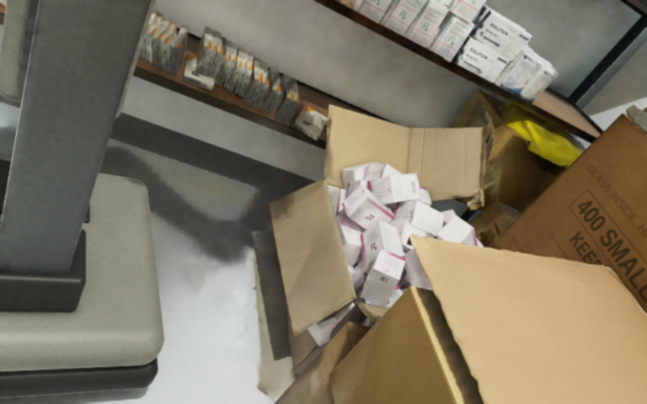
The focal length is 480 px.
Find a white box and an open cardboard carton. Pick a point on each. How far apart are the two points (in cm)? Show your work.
White box: pixel (478, 55), depth ≈ 131.2 cm
Open cardboard carton: pixel (307, 215), depth ≈ 127.8 cm
Offset in the image plane ≈ 63.2 cm
Depth offset = 131.2 − 127.8 = 3.4 cm
Total distance = √(offset in the image plane² + depth offset²) = √(63.2² + 3.4²) = 63.3 cm
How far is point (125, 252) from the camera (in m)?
0.981
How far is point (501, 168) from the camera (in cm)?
153.1
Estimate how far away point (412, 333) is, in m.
0.668
